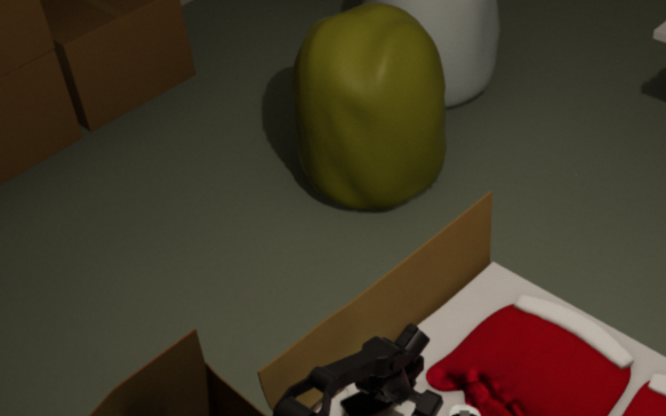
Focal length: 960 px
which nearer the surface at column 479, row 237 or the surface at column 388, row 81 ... the surface at column 479, row 237
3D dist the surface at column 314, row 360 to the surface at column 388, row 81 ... 4.7 ft
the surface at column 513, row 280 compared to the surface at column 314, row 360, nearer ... the surface at column 314, row 360
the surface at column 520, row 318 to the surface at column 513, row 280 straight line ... 0.5 ft
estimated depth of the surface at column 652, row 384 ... 7.0 ft
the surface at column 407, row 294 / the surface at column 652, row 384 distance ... 1.9 ft
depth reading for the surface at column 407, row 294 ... 7.4 ft
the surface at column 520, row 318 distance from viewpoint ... 7.6 ft
